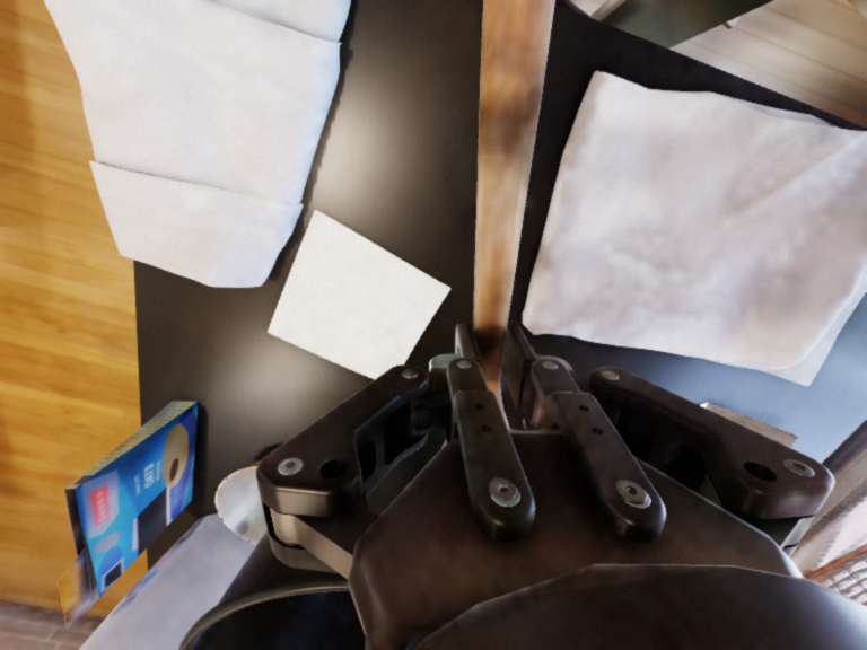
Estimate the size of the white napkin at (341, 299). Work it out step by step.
Actual span ≈ 16.8 cm
Edge pixels: (290, 269), (416, 342)
Span in the image = sqrt((416 - 290)^2 + (342 - 269)^2) = 146 px
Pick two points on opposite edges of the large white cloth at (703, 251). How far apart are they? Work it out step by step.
Actual span ≈ 26.5 cm
Edge pixels: (684, 355), (733, 98)
Span in the image = sqrt((733 - 684)^2 + (355 - 98)^2) = 262 px
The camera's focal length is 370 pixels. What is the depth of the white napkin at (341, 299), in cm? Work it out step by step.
Distance = focal length * actual span / span in the image = 370 * 16.8 / 146 = 42.6 cm
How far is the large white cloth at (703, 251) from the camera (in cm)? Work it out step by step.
Distance = focal length * actual span / span in the image = 370 * 26.5 / 262 = 37.4 cm
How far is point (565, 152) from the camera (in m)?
0.354
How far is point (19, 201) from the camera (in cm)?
111.2
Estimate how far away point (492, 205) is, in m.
0.141
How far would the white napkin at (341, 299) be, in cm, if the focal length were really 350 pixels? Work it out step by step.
Distance = focal length * actual span / span in the image = 350 * 16.8 / 146 = 40.3 cm
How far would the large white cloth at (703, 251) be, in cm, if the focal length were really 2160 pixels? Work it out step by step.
Distance = focal length * actual span / span in the image = 2160 * 26.5 / 262 = 218.5 cm
